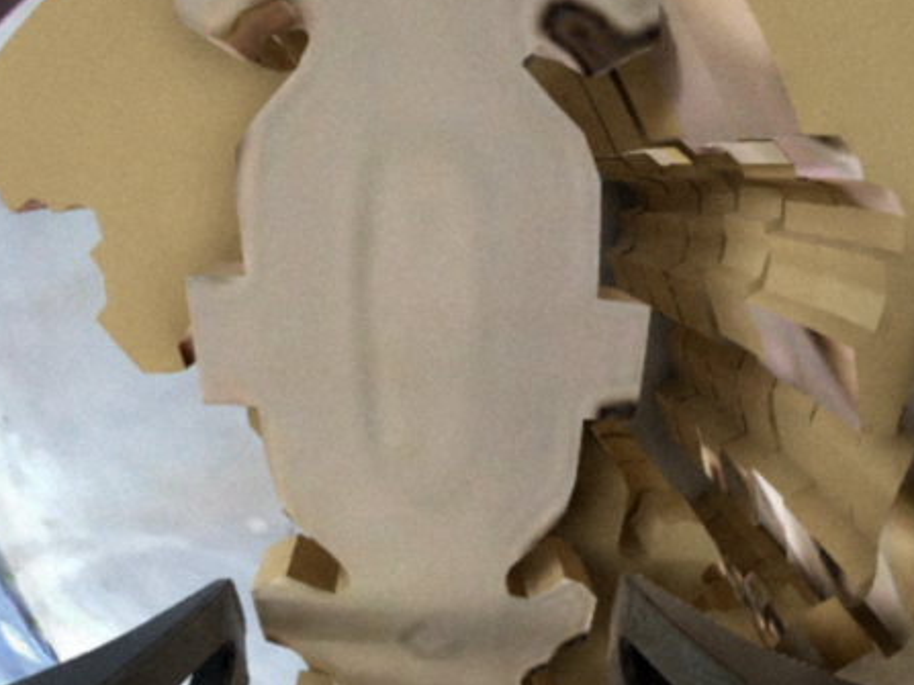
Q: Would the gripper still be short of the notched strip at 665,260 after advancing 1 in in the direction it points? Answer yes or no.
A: yes
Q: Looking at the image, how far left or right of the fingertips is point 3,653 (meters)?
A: About 0.249 m to the left.
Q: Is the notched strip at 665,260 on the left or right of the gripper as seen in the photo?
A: Should be right.
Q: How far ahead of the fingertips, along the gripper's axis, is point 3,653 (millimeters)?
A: About 63 mm.
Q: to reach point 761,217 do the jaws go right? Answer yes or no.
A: yes
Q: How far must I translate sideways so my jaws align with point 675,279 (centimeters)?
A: 5.2 cm to the right, more or less.
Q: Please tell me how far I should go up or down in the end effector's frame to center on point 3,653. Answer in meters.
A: It's 0.137 m down in the gripper's frame.
